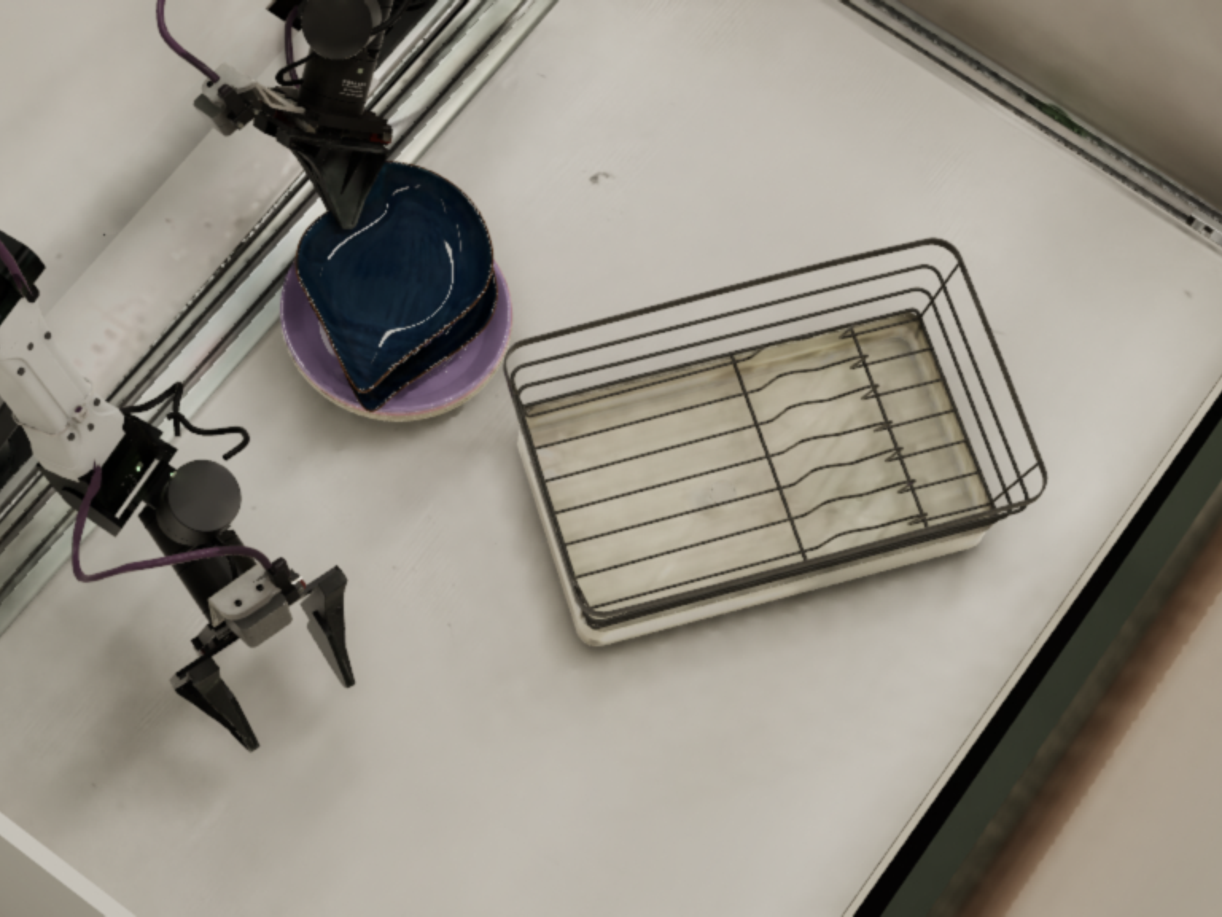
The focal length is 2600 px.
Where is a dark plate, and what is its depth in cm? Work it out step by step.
Pixel: (433, 252)
Edge pixels: (321, 321), (472, 200)
Size in the image = √((472 - 321)² + (321 - 200)²) = 193 px
Actual size ≈ 16.9 cm
Distance = focal length · actual size / size in the image = 2600 · 16.9 / 193 = 227.7 cm
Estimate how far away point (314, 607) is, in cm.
208.0
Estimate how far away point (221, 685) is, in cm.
202.5
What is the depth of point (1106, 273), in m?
2.37
